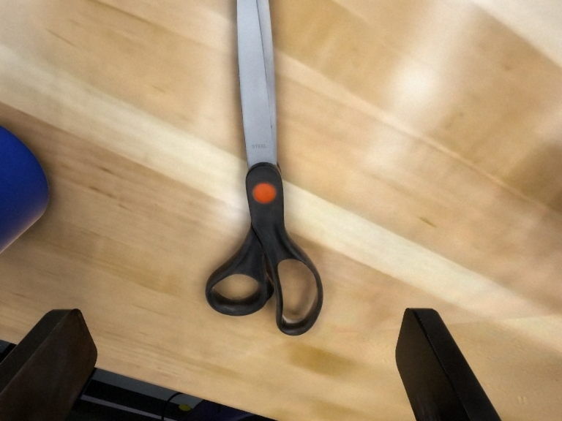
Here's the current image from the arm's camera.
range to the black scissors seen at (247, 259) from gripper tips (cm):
7.5
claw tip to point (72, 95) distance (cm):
12.6
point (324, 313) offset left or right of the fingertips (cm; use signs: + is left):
-3.9
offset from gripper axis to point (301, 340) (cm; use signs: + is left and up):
(-2.4, -11.4)
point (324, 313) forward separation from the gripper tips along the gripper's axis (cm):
7.8
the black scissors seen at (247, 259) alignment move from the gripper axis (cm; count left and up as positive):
(0.9, -3.4)
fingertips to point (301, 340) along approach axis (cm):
7.8
